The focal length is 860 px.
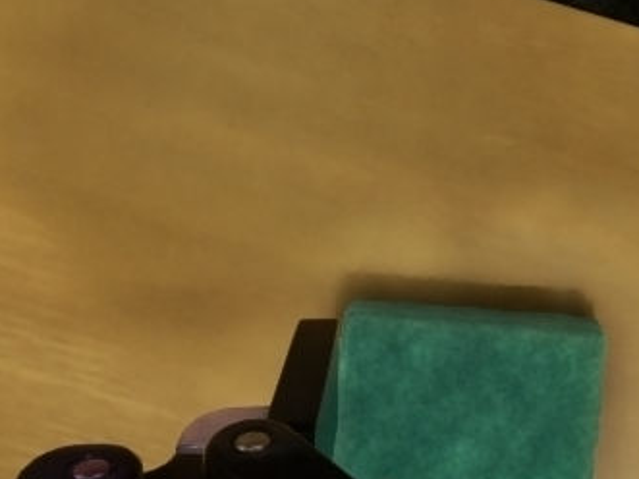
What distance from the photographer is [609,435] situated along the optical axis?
21.4 cm

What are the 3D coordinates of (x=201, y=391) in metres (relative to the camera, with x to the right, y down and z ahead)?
(-0.028, 0.036, 0.224)

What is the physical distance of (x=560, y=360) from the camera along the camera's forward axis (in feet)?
0.65

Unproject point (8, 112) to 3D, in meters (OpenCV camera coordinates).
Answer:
(-0.075, -0.032, 0.221)

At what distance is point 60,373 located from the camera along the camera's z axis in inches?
8.94

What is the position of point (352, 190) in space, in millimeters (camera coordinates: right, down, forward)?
(9, -12, 214)

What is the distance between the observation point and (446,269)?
21.4 cm

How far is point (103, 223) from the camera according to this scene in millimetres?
222

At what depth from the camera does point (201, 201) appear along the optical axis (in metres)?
0.22

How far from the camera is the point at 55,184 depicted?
0.728ft

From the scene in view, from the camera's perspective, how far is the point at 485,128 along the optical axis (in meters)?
0.21

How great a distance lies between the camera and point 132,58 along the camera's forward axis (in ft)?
0.71
